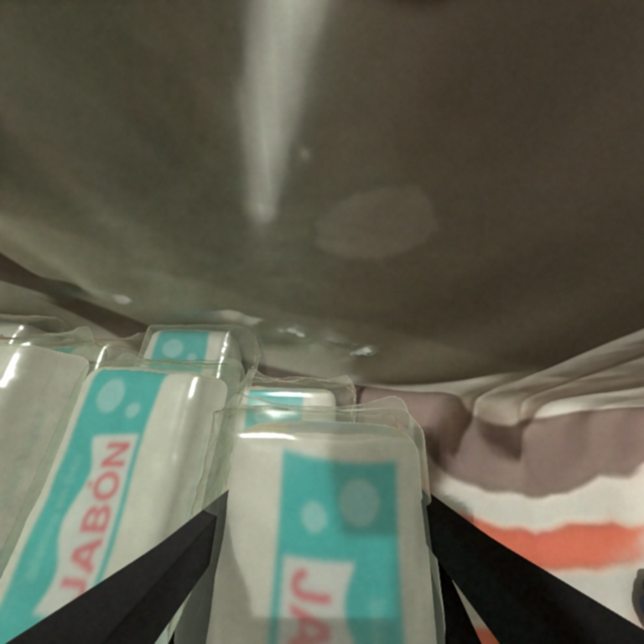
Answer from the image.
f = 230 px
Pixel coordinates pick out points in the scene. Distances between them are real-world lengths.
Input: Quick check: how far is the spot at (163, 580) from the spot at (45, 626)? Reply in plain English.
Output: The Euclidean distance from the spot at (163, 580) to the spot at (45, 626) measures 0.014 metres.
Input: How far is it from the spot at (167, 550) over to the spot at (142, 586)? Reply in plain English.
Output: distance from the spot at (167, 550) to the spot at (142, 586) is roughly 0.009 metres
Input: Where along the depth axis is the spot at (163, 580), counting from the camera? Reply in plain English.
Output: The distance from the camera to the spot at (163, 580) comes out to 0.040 metres.
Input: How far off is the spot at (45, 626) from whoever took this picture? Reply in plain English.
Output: The camera is separated from the spot at (45, 626) by 0.031 metres.
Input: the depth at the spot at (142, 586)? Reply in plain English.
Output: The depth at the spot at (142, 586) is 0.037 metres.
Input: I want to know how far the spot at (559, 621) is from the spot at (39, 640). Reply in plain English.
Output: The segment joining the spot at (559, 621) and the spot at (39, 640) has a length of 0.067 metres.
